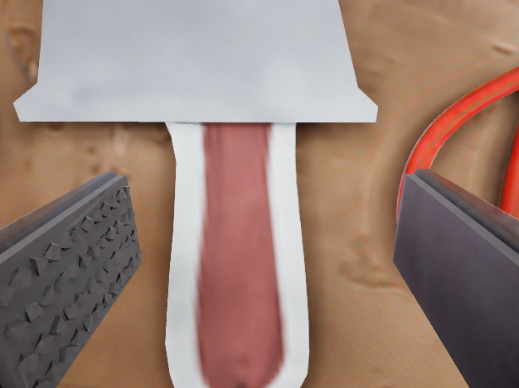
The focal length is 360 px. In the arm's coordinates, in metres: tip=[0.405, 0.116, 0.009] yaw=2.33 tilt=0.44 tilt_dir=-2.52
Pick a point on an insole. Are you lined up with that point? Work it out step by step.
Insole: at (259, 257)
Going straight down, the gripper lands at: (261, 224)
Error right in the image ≈ 0.000 m
Error up in the image ≈ -0.012 m
Image right, in the arm's axes = (cos(yaw), sin(yaw)) = (cos(2.33), sin(2.33)) = (-0.688, 0.725)
Image up, in the arm's axes = (-sin(yaw), cos(yaw)) = (-0.725, -0.688)
Move = error right × image right + error up × image up = 0.000 × (-0.688, 0.725) + (-0.012) × (-0.725, -0.688) = (0.009, 0.008) m
Target = tip + move = (0.405, 0.116) + (0.009, 0.008) = (0.414, 0.124) m
Length of the move = √(0.009² + 0.008²) = 0.012 m
Lined up (within 0.02 m)? 0.012 < 0.02, so yes
